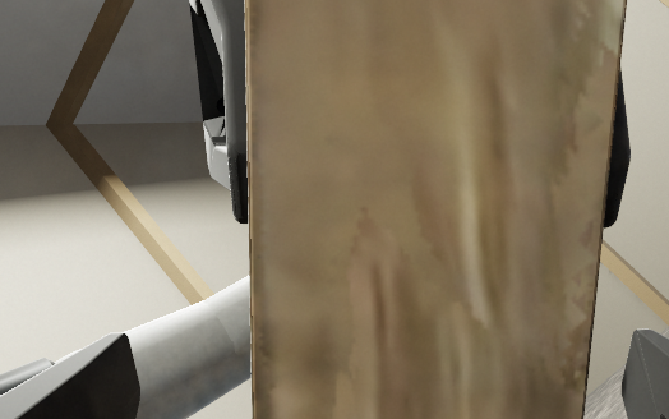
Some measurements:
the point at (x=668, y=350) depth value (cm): 9.8
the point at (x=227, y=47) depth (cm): 12.2
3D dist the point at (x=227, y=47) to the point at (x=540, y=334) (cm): 7.3
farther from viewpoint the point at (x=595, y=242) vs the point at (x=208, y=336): point at (x=208, y=336)
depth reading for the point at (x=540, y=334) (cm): 11.0
